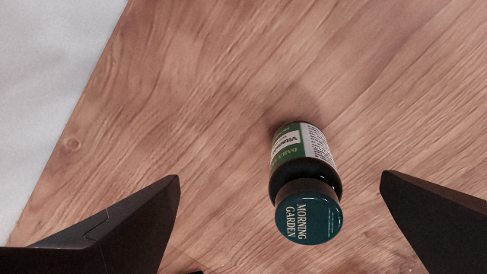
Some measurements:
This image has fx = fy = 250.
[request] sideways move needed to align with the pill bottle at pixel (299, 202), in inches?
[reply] 0.6 in right
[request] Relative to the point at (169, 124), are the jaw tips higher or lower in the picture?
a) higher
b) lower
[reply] b
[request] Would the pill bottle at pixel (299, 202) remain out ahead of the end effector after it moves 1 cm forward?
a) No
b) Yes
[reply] b
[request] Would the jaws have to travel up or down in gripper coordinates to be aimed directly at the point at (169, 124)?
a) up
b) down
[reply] b
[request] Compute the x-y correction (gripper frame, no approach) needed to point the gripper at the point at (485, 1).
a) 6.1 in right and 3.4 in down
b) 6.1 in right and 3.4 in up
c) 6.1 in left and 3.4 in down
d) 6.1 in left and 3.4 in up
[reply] b
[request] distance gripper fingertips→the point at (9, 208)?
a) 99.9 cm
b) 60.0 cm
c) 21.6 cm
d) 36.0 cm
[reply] d
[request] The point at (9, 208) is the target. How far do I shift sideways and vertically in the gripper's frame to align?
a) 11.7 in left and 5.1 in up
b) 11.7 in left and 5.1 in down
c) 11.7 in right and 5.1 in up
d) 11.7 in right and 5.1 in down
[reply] b
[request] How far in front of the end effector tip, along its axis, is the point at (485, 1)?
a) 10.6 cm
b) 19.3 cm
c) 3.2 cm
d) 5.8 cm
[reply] a
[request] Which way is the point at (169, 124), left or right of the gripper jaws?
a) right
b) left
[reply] b
